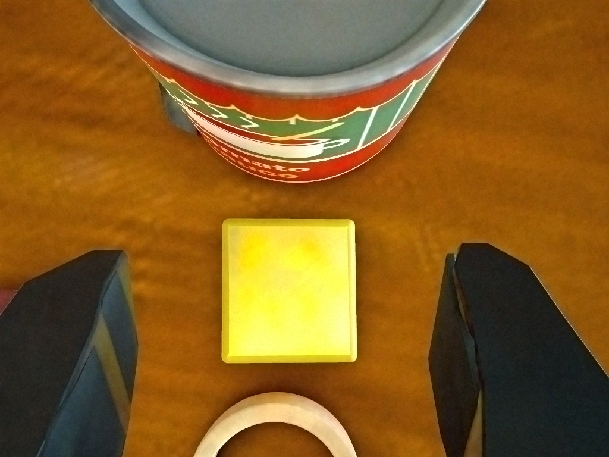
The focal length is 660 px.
[request] which of the spot at 377,71 and the ring @ 214,437 does the camera see from farther away
A) the spot at 377,71
B) the ring @ 214,437
[reply] B
[request] What distance separates the spot at 185,27 from the camera?
A) 23 cm
B) 10 cm
C) 16 cm
D) 35 cm
[reply] B
[request] how far away is the yellow cube @ 266,273 from the camera in this shot
A) 29 cm
B) 14 cm
[reply] B
